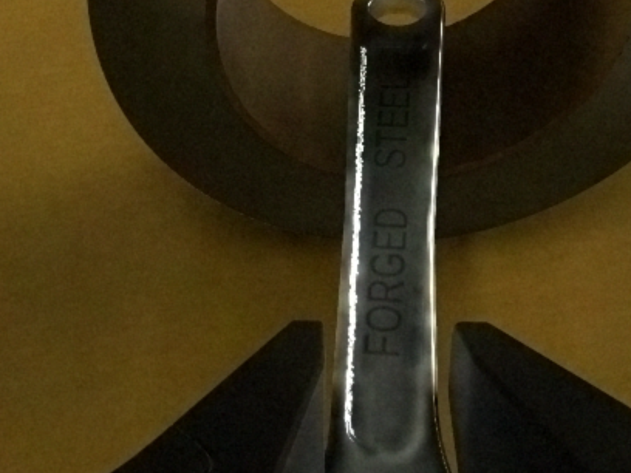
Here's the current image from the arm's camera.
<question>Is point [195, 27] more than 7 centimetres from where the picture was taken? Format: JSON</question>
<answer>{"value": true}</answer>
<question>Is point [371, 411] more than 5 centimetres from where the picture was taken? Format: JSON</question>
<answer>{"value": true}</answer>
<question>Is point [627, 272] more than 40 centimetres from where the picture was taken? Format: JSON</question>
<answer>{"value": false}</answer>
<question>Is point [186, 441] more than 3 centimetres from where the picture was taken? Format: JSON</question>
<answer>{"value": true}</answer>
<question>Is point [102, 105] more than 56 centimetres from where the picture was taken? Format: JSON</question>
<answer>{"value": false}</answer>
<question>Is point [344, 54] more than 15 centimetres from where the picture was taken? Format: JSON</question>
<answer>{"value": true}</answer>
